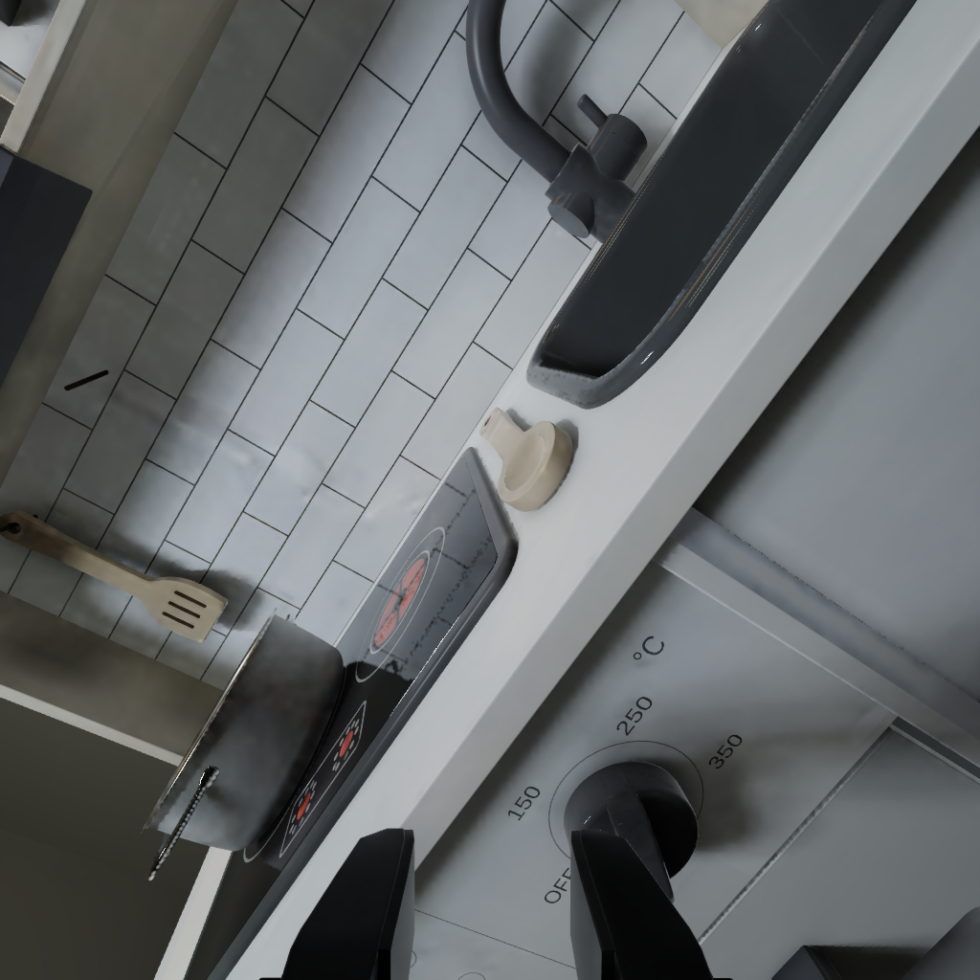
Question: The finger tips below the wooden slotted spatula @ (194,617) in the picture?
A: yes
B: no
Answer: A

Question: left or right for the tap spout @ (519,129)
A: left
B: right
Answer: B

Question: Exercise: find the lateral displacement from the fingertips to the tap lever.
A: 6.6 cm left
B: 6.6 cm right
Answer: B

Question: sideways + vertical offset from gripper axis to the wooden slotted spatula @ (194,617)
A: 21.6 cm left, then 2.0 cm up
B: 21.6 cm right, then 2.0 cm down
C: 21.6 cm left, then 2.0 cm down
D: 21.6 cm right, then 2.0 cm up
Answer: C

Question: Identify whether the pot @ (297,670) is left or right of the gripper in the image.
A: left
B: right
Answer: A

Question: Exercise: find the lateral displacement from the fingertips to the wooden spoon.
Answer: 1.9 cm right

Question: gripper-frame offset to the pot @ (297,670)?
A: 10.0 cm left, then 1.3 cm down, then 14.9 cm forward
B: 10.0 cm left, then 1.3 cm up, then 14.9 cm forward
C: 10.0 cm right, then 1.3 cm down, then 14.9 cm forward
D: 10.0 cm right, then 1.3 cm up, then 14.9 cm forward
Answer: A

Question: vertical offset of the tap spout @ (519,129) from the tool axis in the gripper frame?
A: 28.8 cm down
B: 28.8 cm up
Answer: B

